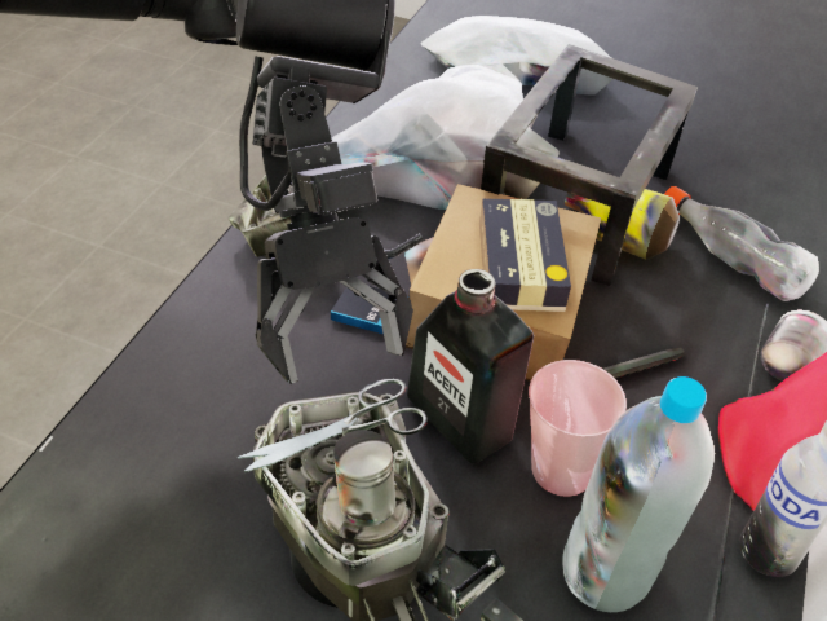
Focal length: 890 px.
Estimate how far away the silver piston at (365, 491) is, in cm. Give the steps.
Physical size ≈ 8.0 cm
Edge pixels: (361, 429), (368, 526)
Apparent size = √((368 − 361)² + (526 − 429)²) = 97 px
Distance = focal length × physical size / apparent size = 890 × 8.0 / 97 = 73.4 cm
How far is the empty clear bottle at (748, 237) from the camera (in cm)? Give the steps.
Physical size ≈ 6.8 cm
Edge pixels: (730, 266), (759, 222)
Apparent size = √((759 − 730)² + (266 − 222)²) = 53 px
Distance = focal length × physical size / apparent size = 890 × 6.8 / 53 = 114.2 cm
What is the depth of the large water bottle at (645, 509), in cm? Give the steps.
Physical size ≈ 8.4 cm
Edge pixels: (588, 486), (684, 526)
Apparent size = √((684 − 588)² + (526 − 486)²) = 104 px
Distance = focal length × physical size / apparent size = 890 × 8.4 / 104 = 71.9 cm
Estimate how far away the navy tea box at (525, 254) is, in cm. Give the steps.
Physical size ≈ 9.7 cm
Edge pixels: (482, 254), (565, 254)
Apparent size = 565 − 482 = 83 px
Distance = focal length × physical size / apparent size = 890 × 9.7 / 83 = 104.0 cm
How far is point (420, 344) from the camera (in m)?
0.95
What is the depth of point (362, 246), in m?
0.72
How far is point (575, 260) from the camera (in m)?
1.09
